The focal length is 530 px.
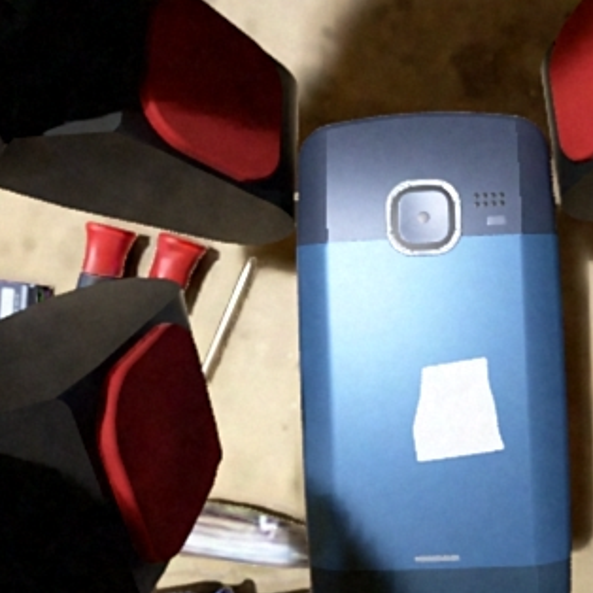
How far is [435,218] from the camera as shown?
0.360 feet

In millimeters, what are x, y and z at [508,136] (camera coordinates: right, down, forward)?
(47, -35, 107)

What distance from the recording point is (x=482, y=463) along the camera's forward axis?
4.13 inches

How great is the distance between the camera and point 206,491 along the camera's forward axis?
0.107 metres

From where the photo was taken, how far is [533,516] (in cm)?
10.1

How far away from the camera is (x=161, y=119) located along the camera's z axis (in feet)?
0.337

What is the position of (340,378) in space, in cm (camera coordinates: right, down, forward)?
(1.2, 1.7, 11.5)

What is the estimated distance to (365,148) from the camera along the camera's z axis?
0.383 feet

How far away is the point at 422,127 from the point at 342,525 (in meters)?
0.087

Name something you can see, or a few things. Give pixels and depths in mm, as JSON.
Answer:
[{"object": "blue phone back cover", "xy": [433, 380], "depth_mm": 109}]

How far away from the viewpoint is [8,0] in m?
0.105

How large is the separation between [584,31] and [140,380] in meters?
0.104

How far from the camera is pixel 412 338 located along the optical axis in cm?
11.0
